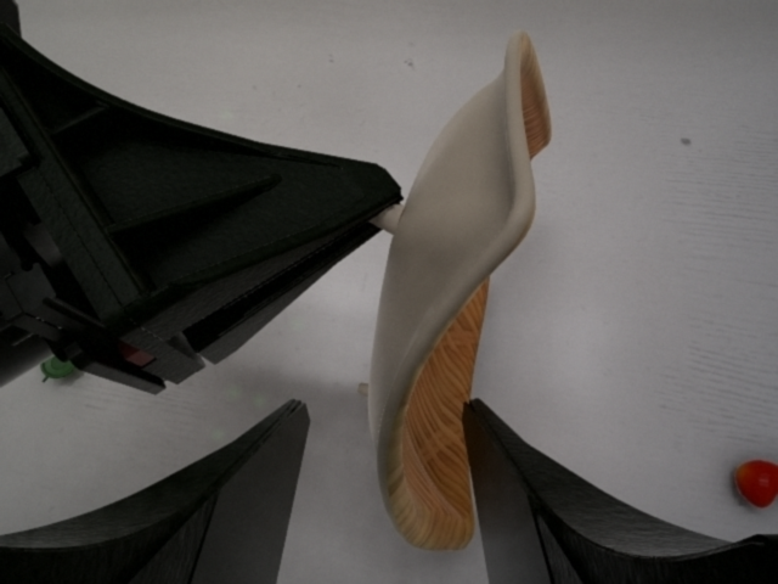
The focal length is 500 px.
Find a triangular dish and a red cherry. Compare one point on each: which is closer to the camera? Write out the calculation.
Triangular dish: at (419, 472), depth ~ 22.2 cm
Red cherry: at (749, 476), depth ~ 26.5 cm
Comparison: 22.2 < 26.5
Answer: triangular dish
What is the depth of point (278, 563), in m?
0.122
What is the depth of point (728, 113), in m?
0.350
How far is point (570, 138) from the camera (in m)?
0.359
